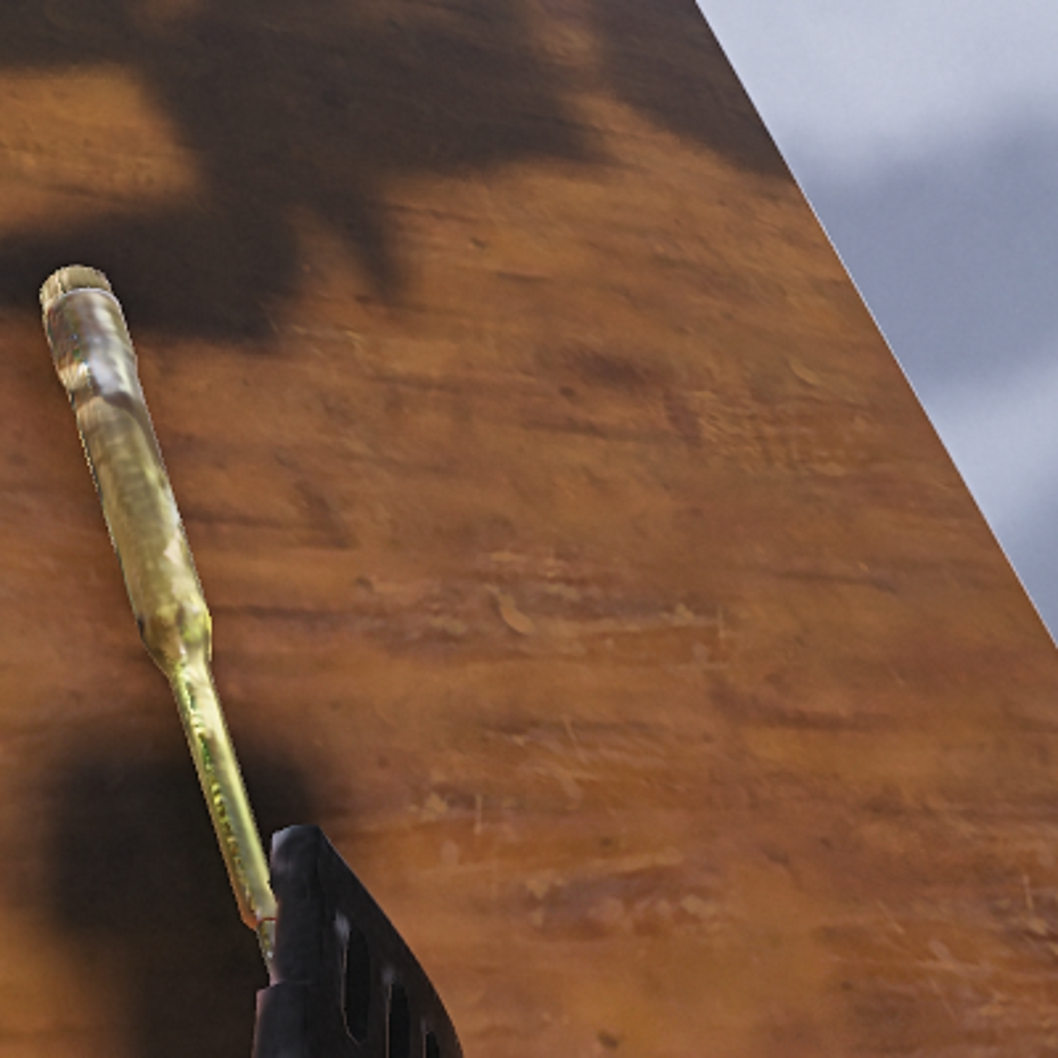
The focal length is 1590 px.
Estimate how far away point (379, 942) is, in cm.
8.5
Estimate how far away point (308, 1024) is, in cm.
7.4
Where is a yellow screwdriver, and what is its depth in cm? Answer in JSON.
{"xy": [107, 435], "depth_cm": 27.4}
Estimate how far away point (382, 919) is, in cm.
8.6
